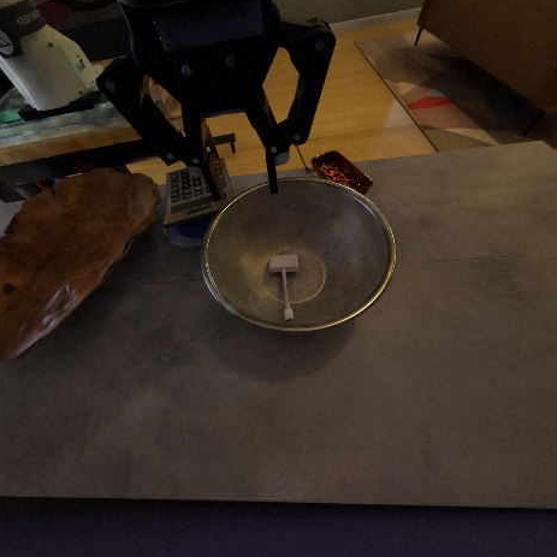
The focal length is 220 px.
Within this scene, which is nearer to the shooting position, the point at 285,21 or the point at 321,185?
the point at 285,21

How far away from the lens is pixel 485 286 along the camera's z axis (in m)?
0.271

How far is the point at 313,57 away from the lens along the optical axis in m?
0.119

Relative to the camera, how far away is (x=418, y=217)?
32.8 cm

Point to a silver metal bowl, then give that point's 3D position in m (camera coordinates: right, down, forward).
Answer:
[338, 294], at (0.069, 0.018, 0.263)

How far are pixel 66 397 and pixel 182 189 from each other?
30.0cm

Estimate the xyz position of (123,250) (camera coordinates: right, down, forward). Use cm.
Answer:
(-20.8, -3.7, 27.9)

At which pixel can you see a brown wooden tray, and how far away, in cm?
(92, 233), 34.6 cm

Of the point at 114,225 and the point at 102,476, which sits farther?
the point at 114,225

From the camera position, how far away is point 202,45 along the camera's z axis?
110 millimetres

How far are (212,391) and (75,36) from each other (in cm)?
123.9

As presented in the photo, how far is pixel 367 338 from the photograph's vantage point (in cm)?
25.1

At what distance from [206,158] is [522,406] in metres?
0.355

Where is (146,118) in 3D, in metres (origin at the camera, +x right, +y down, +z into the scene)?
(-0.090, -0.108, 0.138)

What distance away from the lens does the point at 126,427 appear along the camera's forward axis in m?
0.222

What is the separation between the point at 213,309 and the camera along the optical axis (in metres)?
0.279

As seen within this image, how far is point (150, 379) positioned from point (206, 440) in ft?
0.297

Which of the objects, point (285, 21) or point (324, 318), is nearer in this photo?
point (285, 21)

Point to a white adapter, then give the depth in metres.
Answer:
(279, 262), 0.286 metres

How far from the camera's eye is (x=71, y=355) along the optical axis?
261mm
